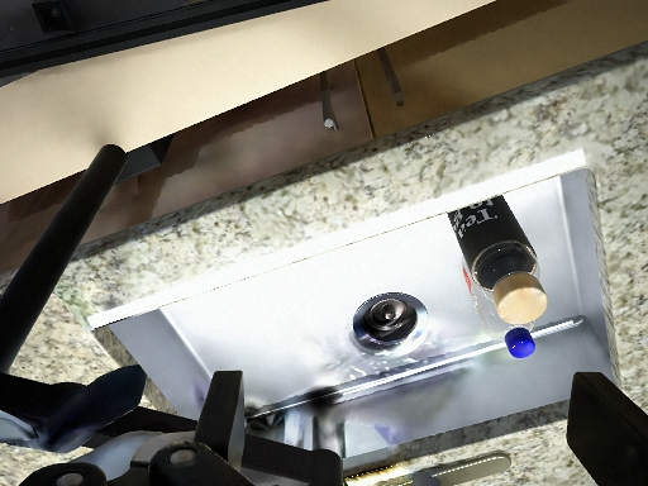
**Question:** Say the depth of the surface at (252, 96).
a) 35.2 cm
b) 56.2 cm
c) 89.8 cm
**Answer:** b) 56.2 cm

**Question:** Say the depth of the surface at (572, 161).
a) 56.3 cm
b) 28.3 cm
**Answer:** a) 56.3 cm

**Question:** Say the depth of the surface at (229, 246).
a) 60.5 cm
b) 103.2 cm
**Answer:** a) 60.5 cm

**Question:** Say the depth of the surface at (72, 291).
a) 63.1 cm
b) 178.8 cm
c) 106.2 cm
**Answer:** a) 63.1 cm

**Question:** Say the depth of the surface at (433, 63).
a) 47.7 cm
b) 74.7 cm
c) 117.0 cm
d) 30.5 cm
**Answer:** b) 74.7 cm

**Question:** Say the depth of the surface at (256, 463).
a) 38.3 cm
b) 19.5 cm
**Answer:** a) 38.3 cm

